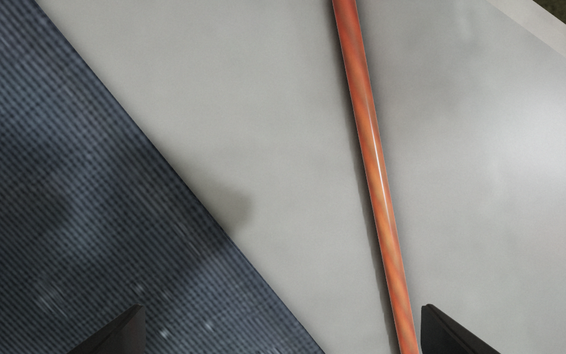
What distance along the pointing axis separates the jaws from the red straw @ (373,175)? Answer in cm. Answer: 5.3 cm
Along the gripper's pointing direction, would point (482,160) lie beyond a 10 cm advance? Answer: no
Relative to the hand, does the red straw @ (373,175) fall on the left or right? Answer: right
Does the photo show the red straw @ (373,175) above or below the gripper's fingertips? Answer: above
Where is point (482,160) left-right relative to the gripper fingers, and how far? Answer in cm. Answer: right by 8.4 cm
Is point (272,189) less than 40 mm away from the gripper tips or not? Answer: no
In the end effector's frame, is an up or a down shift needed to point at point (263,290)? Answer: down
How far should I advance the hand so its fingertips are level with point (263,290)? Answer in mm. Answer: 69 mm
